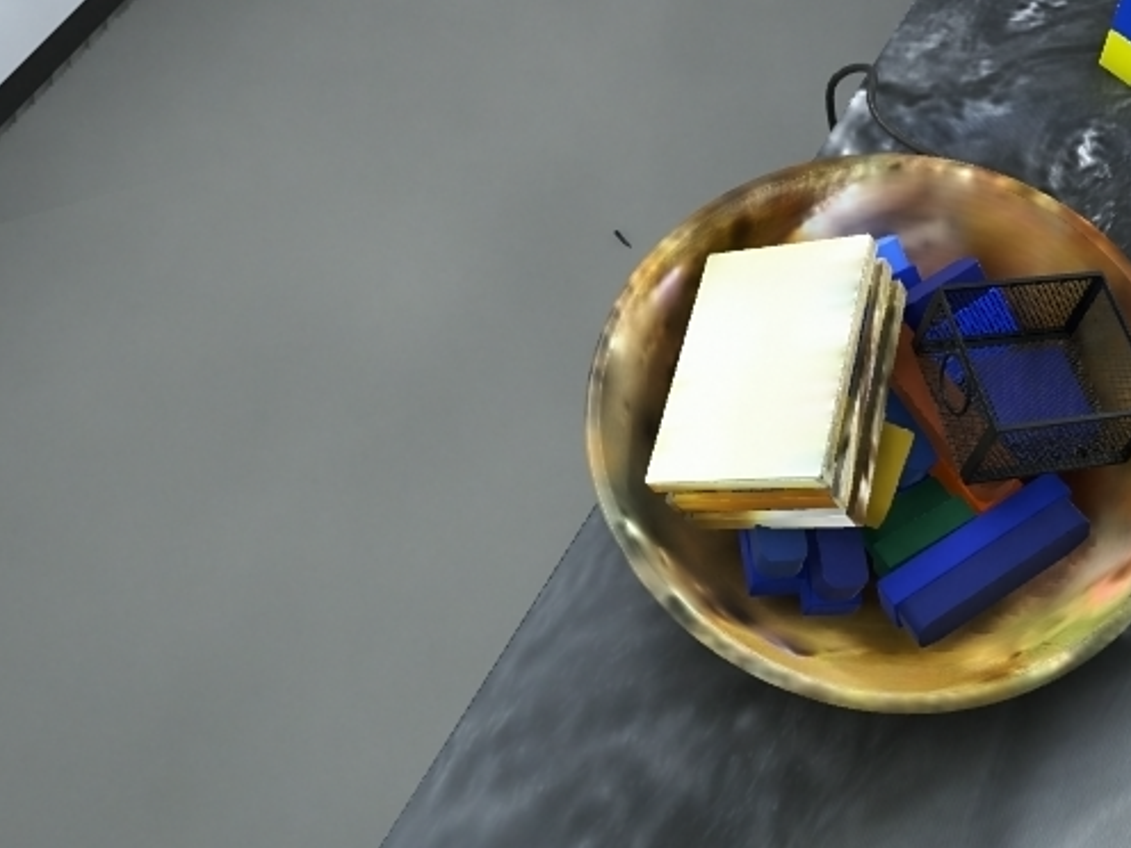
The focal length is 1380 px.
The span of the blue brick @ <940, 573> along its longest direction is 5.0in.
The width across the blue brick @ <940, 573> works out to 1.9in.
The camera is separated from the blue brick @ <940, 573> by 31.3in.
